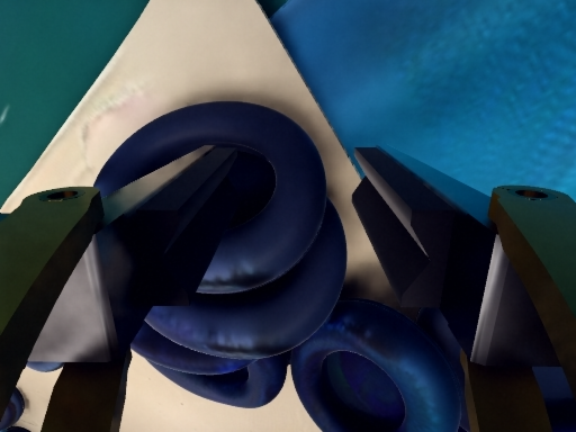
How much more must the gripper move forward for its fingers to be level with point (9, 37)?

0.096 meters

Sideways, where's point (173, 395) compared to the fingertips?

Left: 0.105 meters

How far are the gripper fingertips from point (186, 404)?

0.270 meters

How far forward until the jaws are level with point (173, 395)?

0.109 meters

sideways and vertical correction to aim the gripper at point (9, 37)?

Left: 0.164 meters and up: 0.056 meters

